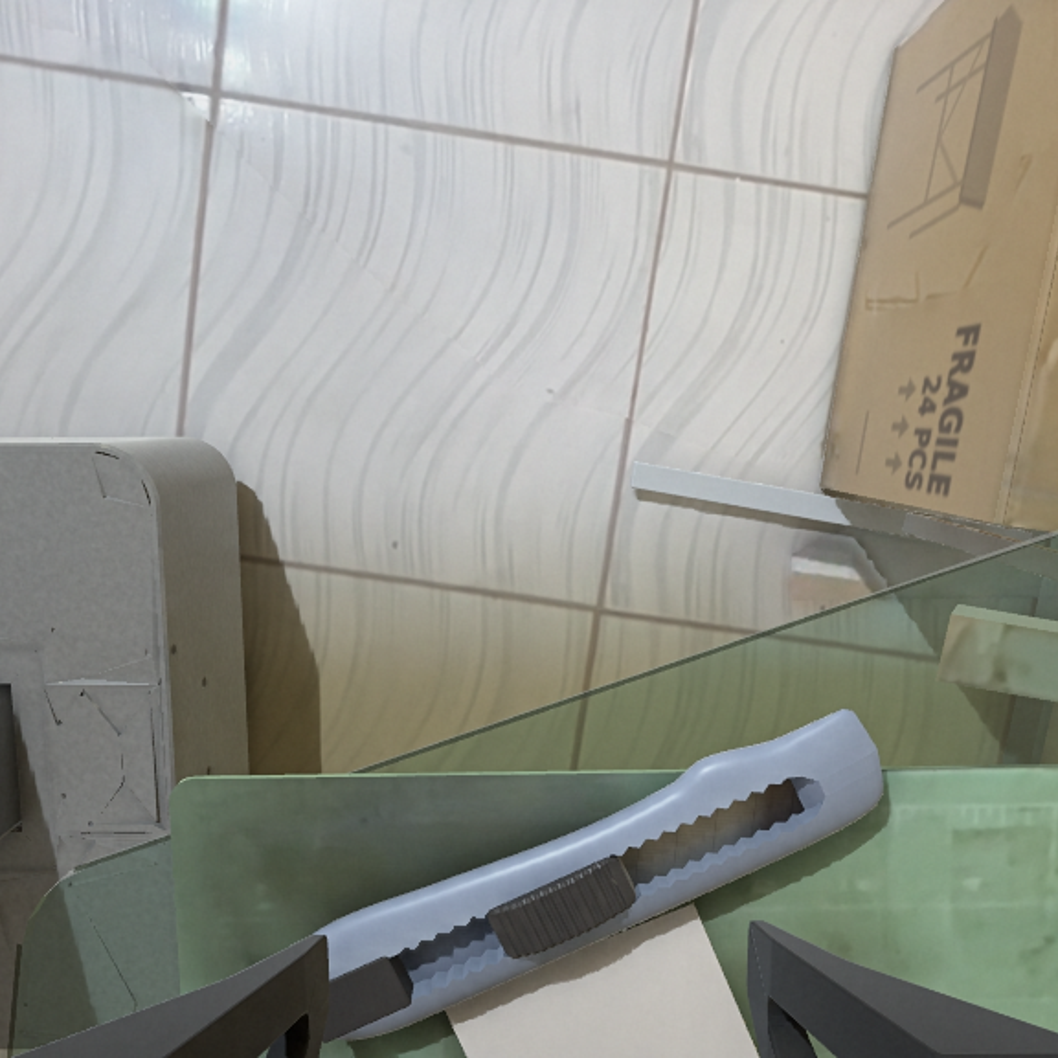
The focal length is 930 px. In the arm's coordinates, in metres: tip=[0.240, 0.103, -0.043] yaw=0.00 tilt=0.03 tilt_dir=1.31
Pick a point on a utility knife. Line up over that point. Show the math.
Utility knife: pixel (673, 855)
Where the gripper would land: (536, 829)
Gap right in the picture ≈ 0.032 m
Gap up in the picture ≈ -0.004 m
Picture right, in the arm's axes = (cos(yaw), sin(yaw)) = (cos(0.00), sin(0.00)) = (1.000, 0.000)
Picture up, in the arm's axes = (-sin(yaw), cos(yaw)) = (0.000, 1.000)
Move = gap right * picture right + gap up * picture up = 0.032 * (1.000, 0.000) + (-0.004) * (0.000, 1.000) = (0.032, -0.004) m
Target = tip + move = (0.240, 0.103) + (0.032, -0.004) = (0.272, 0.099) m
Length of the move = sqrt(0.032^2 + (-0.004)^2) = 0.032 m
Already lined up (within 0.02 m)? 0.032 >= 0.02, so no
